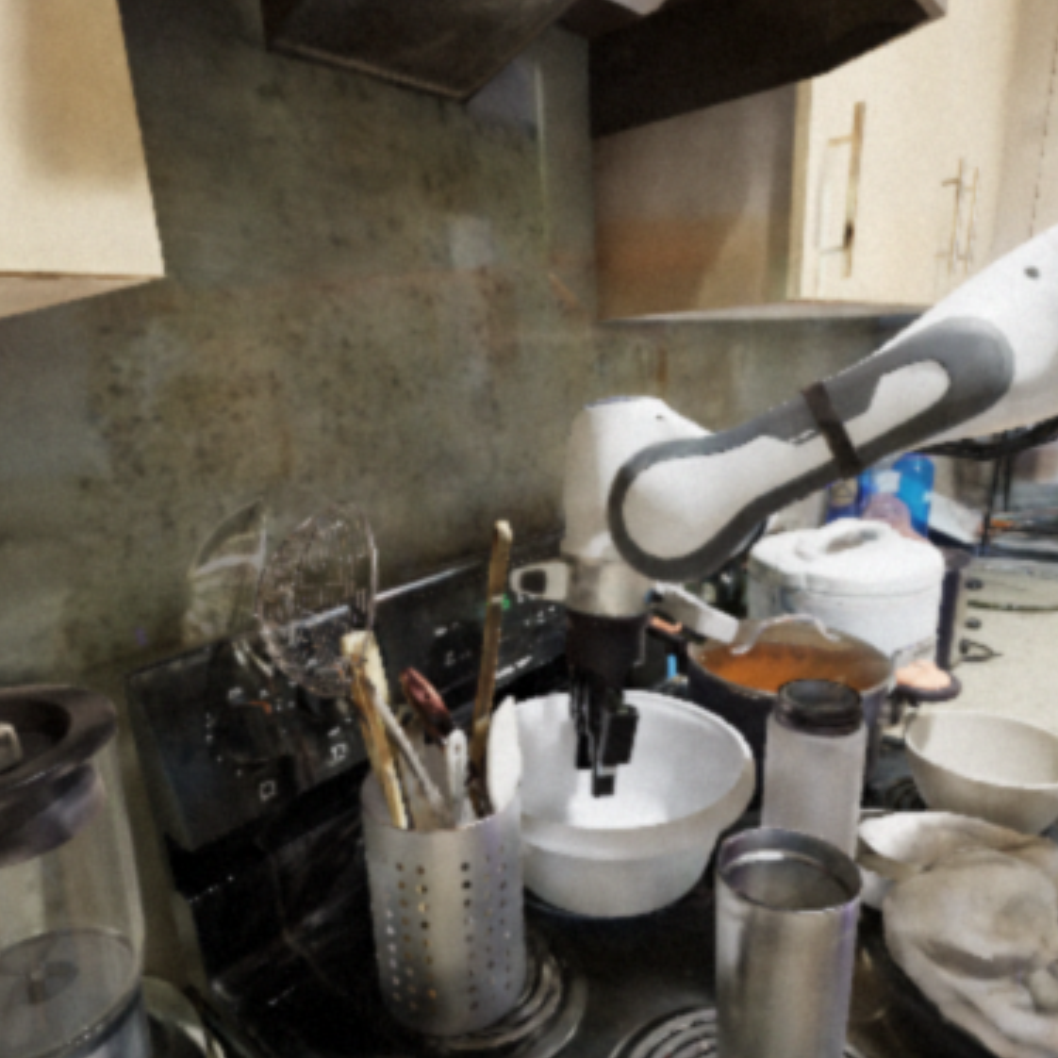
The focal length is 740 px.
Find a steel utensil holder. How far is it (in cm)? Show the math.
Location: (420, 1002)
Opposite edges: (371, 902), (522, 897)
Apparent size = √((522 - 371)² + (902 - 897)²) = 151 px
Actual size ≈ 11.2 cm
Distance = focal length · actual size / apparent size = 740 · 11.2 / 151 = 54.9 cm
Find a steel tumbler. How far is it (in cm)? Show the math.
Location: (768, 920)
Opposite edges: (715, 998), (848, 998)
Apparent size = 848 - 715 = 133 px
Actual size ≈ 7.4 cm
Distance = focal length · actual size / apparent size = 740 · 7.4 / 133 = 41.2 cm
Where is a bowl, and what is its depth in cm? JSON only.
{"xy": [1036, 773], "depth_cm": 77.5}
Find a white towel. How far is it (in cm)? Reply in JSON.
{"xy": [954, 923], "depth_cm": 56.4}
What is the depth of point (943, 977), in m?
0.558
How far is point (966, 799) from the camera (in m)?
0.710
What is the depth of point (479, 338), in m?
0.907
